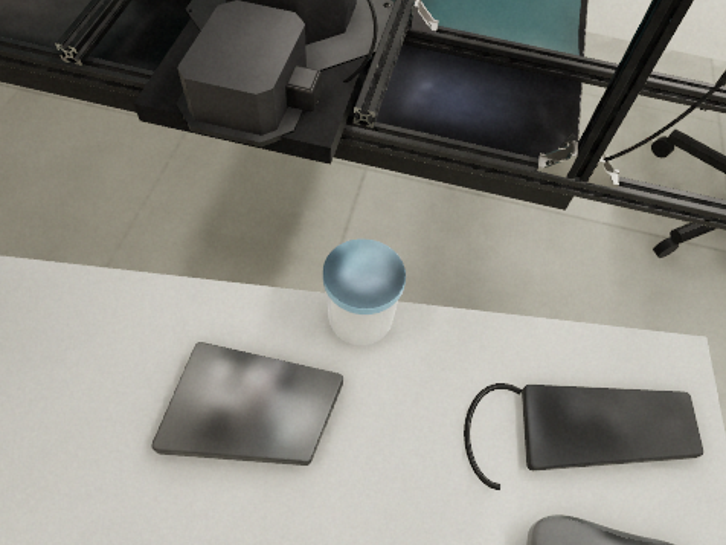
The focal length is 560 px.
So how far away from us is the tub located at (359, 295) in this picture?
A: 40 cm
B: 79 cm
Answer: A
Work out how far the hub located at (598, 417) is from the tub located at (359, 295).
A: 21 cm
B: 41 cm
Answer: A
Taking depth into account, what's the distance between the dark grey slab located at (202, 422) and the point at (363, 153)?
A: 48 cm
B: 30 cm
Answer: B
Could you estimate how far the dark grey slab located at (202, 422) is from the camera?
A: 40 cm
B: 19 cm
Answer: A
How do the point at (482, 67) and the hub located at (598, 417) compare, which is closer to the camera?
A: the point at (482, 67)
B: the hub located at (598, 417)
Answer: B
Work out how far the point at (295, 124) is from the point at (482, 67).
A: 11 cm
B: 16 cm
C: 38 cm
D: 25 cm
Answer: D
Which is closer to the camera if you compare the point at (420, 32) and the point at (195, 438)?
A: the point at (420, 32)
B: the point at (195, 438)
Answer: B
